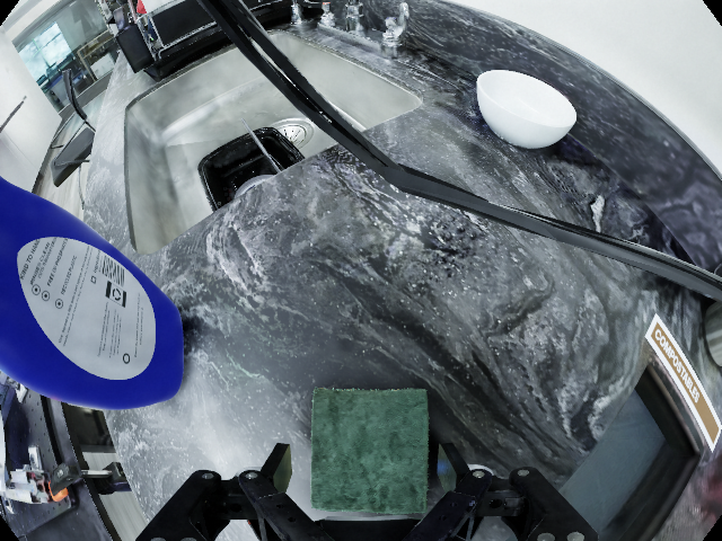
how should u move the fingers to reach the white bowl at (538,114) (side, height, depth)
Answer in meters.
right 0.217m, then up 0.314m, then forward 0.099m
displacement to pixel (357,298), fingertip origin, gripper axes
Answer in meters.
left 0.005m, then up 0.094m, then forward 0.049m
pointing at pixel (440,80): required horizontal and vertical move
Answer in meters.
right 0.109m, then up 0.395m
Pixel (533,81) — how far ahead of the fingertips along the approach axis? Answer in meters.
approx. 0.077m
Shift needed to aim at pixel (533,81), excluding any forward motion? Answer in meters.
right 0.207m, then up 0.349m
